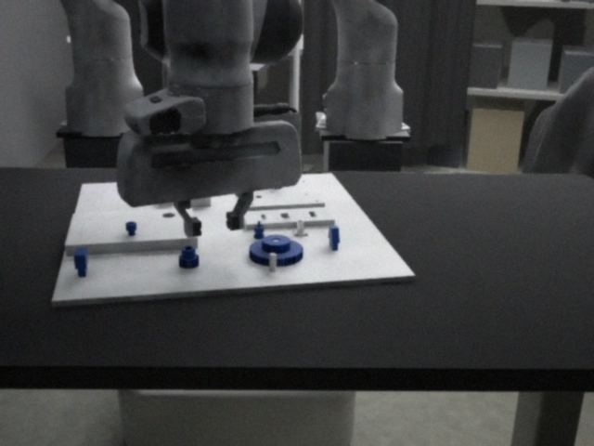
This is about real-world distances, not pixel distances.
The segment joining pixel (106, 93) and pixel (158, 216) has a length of 51.0 cm.
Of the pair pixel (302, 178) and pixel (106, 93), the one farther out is pixel (106, 93).
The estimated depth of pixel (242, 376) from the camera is 63.0 cm.
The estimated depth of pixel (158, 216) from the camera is 90.7 cm.
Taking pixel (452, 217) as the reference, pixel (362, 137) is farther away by 37.3 cm.
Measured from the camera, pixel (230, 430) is 151.3 cm away.
